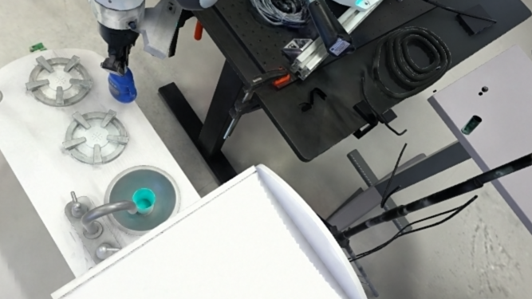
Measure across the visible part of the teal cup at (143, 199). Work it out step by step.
True span ≈ 5.5 cm
Endpoints: (139, 189), (149, 210)
Span in the image = √((149 − 139)² + (210 − 189)²) = 23 px
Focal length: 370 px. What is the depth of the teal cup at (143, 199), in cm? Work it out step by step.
Distance from the camera = focal length × true span / span in the image = 370 × 5.5 / 23 = 88.5 cm
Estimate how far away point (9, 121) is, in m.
0.834
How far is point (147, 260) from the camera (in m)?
0.454
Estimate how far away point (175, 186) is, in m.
0.882
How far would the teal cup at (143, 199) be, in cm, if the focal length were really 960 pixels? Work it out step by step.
Distance from the camera = focal length × true span / span in the image = 960 × 5.5 / 23 = 229.6 cm
